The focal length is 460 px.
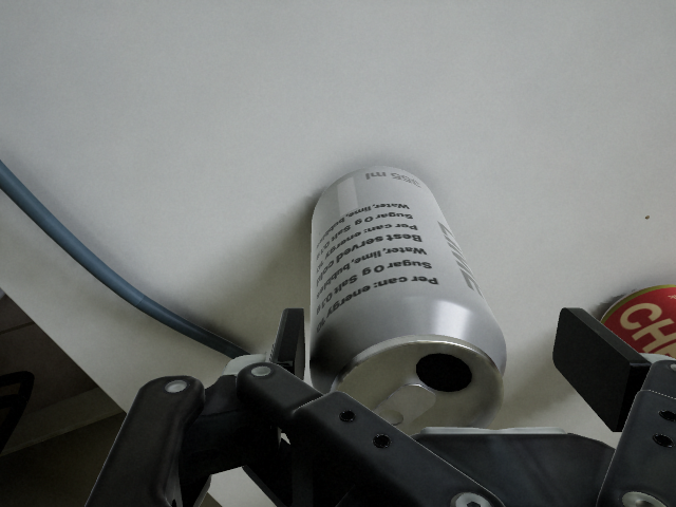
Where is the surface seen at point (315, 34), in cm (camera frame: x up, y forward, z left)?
(9.3, 19.6, 1.0)

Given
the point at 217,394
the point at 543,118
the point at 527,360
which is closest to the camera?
the point at 217,394

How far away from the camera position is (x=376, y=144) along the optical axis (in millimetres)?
223

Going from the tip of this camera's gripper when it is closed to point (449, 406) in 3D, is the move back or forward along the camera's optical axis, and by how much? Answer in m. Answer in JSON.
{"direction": "back", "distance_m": 0.021}

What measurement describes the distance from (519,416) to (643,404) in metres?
0.272

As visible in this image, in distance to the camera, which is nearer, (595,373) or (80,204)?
(595,373)

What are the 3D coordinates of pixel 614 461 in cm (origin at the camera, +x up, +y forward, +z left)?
(-3.5, 7.7, -4.6)

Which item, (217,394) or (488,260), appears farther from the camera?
(488,260)

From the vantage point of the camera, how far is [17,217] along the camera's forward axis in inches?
9.29

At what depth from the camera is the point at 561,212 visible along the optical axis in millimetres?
248

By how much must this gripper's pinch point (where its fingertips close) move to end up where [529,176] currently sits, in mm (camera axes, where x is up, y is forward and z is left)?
(62, 67, -67)

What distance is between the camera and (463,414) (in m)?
0.151

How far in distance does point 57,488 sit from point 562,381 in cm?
122.8

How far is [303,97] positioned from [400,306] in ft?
0.393

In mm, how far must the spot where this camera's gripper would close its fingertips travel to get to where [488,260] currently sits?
110

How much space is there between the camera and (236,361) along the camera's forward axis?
0.123 m

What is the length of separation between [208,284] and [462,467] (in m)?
0.205

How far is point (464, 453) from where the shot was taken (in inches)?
3.44

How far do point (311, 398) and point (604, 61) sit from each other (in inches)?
8.01

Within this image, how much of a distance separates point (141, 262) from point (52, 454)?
126.9 cm

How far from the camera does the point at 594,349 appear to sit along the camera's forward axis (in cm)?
13.5

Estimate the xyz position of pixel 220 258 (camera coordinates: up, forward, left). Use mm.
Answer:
(-3, 254, 65)

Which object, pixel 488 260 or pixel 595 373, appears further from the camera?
pixel 488 260

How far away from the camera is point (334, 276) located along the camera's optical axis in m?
0.161

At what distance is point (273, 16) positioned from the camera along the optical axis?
19.2 centimetres

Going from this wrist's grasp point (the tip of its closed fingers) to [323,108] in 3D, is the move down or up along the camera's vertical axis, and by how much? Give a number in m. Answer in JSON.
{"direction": "up", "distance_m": 0.090}

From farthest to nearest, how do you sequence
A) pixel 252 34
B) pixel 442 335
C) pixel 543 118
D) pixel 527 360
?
pixel 527 360 > pixel 543 118 > pixel 252 34 > pixel 442 335
